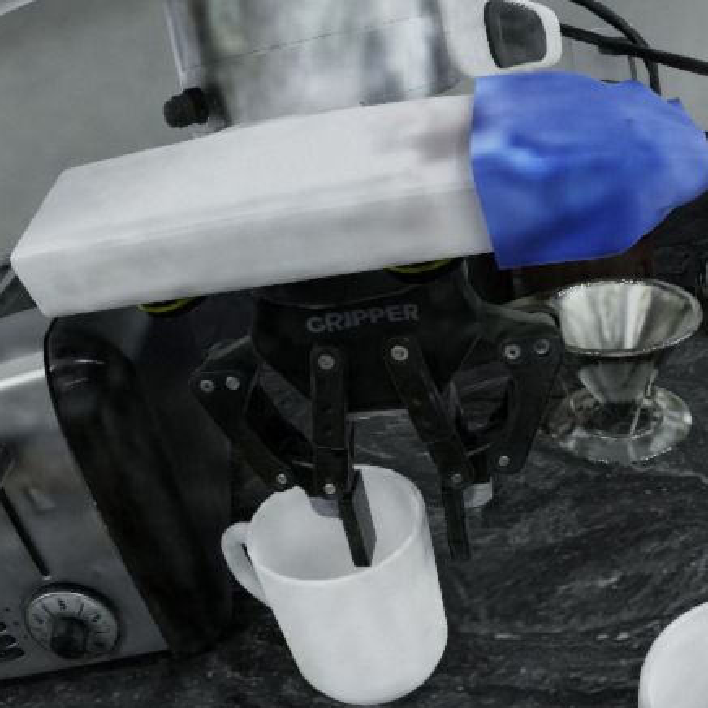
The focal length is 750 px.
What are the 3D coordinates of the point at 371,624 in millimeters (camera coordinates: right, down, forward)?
(6, 110, 291)

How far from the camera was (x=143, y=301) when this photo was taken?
165 mm

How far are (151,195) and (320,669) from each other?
232mm

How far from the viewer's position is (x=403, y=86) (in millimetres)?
195

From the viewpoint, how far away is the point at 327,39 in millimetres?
183

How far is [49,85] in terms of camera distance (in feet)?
2.063

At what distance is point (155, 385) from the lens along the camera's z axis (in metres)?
0.355

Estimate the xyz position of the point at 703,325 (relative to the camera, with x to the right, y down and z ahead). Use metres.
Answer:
(0.290, -0.026, 0.574)

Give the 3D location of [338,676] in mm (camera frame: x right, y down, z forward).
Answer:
(-8, 141, 307)

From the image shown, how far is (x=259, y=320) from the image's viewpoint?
25.8 centimetres

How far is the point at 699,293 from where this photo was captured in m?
0.594

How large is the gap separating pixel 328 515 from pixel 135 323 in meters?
0.139

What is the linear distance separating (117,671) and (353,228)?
0.327 metres

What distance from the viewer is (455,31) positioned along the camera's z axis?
0.674 ft

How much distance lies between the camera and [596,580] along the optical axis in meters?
0.361

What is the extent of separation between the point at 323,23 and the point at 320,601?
0.688 ft
